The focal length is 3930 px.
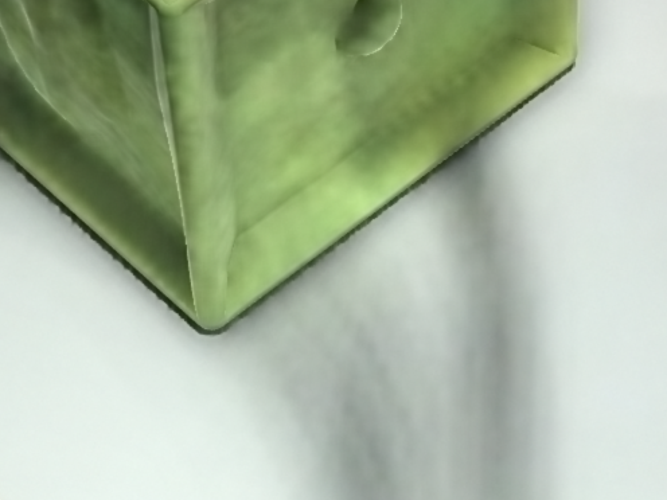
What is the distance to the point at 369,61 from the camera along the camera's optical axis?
0.402 m

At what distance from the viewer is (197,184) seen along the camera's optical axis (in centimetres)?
38.6

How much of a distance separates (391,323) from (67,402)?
3.5 centimetres

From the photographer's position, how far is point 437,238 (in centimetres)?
41.3

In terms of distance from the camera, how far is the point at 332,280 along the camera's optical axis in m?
0.411

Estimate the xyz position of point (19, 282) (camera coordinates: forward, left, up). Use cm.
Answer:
(41.3, 3.3, -0.3)

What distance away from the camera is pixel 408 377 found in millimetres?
403

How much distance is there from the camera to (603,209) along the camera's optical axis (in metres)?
0.415

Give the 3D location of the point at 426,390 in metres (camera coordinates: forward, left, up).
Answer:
(0.402, -0.010, -0.014)

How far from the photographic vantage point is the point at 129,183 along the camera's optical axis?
1.344 feet

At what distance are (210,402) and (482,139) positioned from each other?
0.143 ft

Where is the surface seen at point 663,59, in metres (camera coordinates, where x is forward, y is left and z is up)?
(0.426, -0.036, 0.021)

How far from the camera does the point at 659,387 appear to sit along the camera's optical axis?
1.314 ft

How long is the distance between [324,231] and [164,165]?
21 millimetres

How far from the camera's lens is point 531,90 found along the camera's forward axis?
422mm

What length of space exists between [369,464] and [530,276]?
2.9cm
